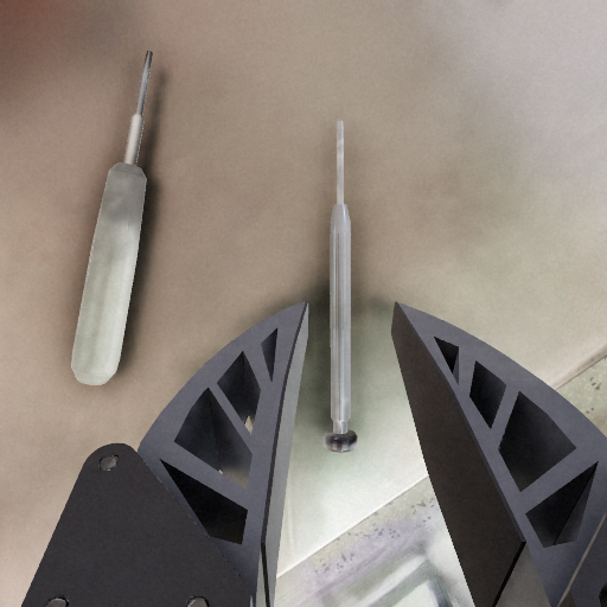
From the viewpoint of this photo, the grey screwdriver at pixel (89, 351) is 0.144 metres away.
From the viewpoint of this photo, the silver screwdriver at pixel (340, 414) is 0.149 metres away.
From the viewpoint of this photo, point (465, 23) is 0.148 metres away.
From the viewpoint of this photo, point (370, 82) is 0.149 metres away.
From the viewpoint of this photo, point (582, 510) is 0.074 metres away.
From the viewpoint of this photo, point (315, 601) is 1.121 metres away.
